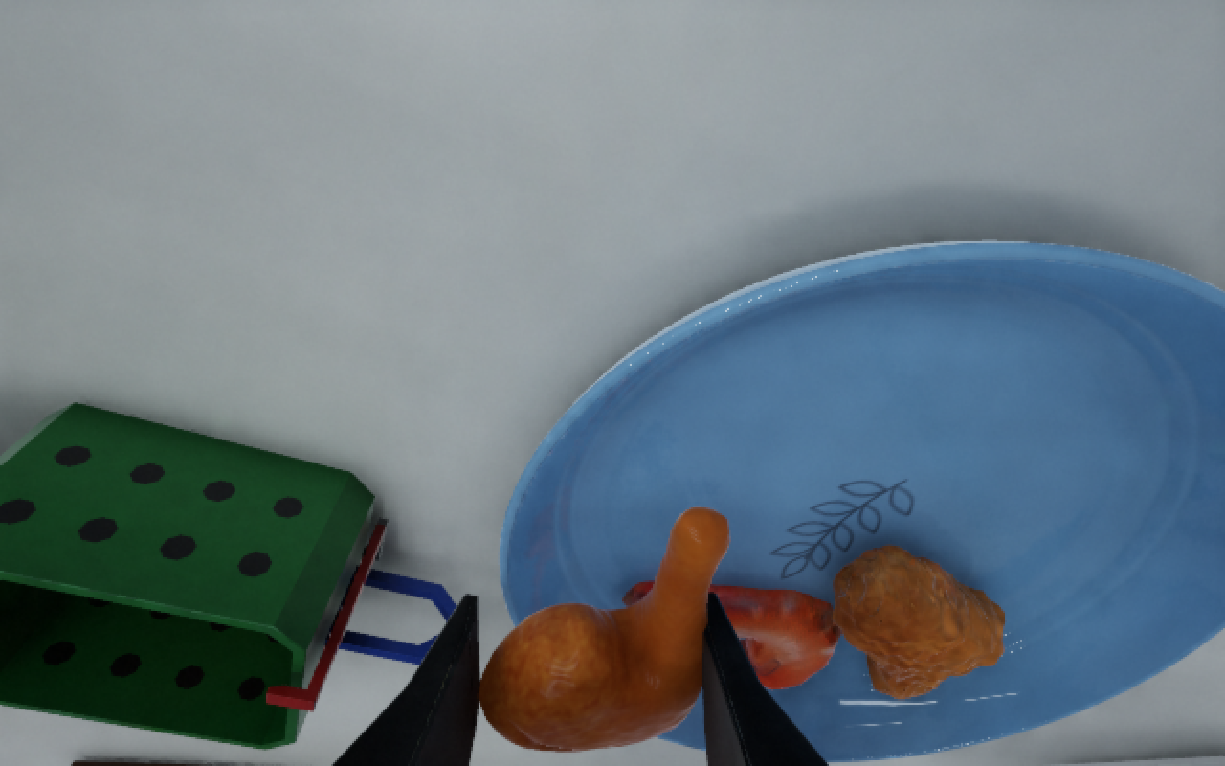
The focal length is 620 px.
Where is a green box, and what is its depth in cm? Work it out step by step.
Pixel: (133, 623)
Edge pixels: (194, 736), (243, 444)
Apparent size = √((243 - 194)² + (736 - 444)²) = 296 px
Actual size ≈ 8.6 cm
Depth = focal length × actual size / apparent size = 620 × 8.6 / 296 = 18.0 cm
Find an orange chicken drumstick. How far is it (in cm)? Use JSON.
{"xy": [538, 675], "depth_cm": 12.1}
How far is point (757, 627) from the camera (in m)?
0.207
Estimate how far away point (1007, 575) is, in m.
0.204
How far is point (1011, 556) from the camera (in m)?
0.199
